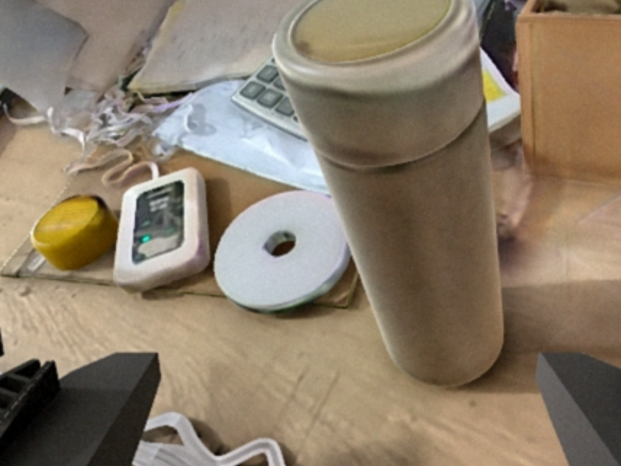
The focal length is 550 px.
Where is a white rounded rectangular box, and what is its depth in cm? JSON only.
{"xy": [155, 250], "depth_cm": 36.4}
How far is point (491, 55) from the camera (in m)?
0.44
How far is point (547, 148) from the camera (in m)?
0.34
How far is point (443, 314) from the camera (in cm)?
22.4
